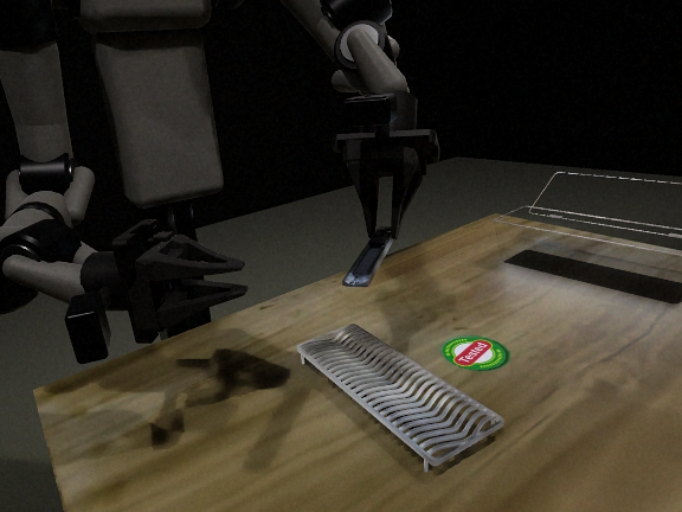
Distance of the silver utility knife at 374,249 from the lens? In mm, please. Reply in plain English.
Relative to the camera, the silver utility knife at 374,249 sits at a depth of 475 mm.
Which one is farther, camera-wise: the slotted tray insert at 327,347 or the clear plastic container at 599,249? Reply in plain English.
Of the slotted tray insert at 327,347 and the clear plastic container at 599,249, the one with the larger depth is the clear plastic container.
Which would the camera see as farther away: point 40,141 or point 21,292? Reply in plain English.
Of point 40,141 and point 21,292, the camera is farther from point 40,141.
Along the viewing direction, how far away is point 40,63? In mm, please. Reply in plain English.
From the viewpoint of this photo, point 40,63 is 620 mm away.
